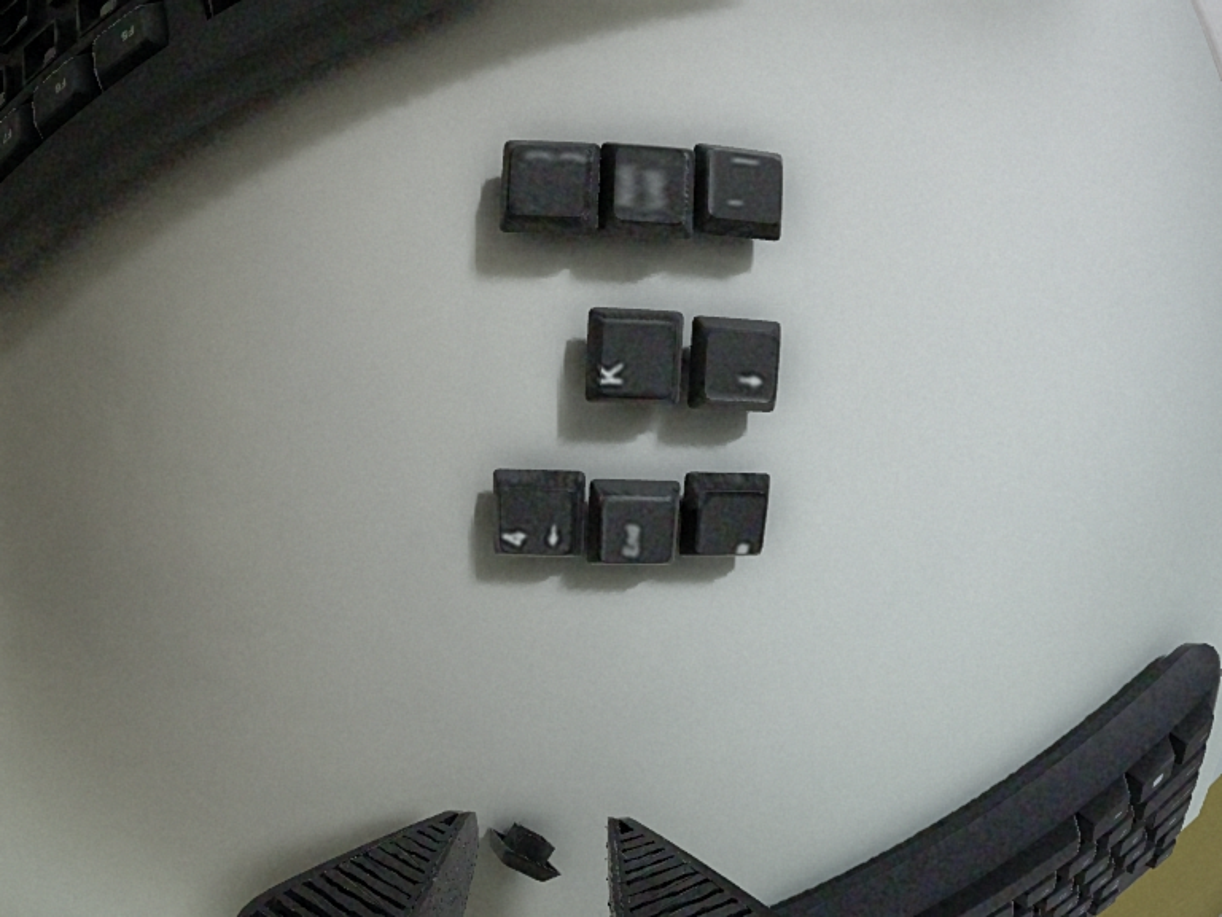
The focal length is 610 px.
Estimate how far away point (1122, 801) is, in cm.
13.4
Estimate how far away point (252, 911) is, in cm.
6.4
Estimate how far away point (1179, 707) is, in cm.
13.8
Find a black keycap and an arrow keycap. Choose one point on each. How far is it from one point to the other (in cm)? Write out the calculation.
Black keycap: at (616, 534), depth ≈ 11.7 cm
Arrow keycap: at (718, 368), depth ≈ 11.1 cm
Gap in the image plane ≈ 3.6 cm
Depth gap = 11.7 − 11.1 = 0.6 cm
Total distance = √(gap in the image plane² + depth gap²) = √(3.6² + 0.6²) = 3.6 cm
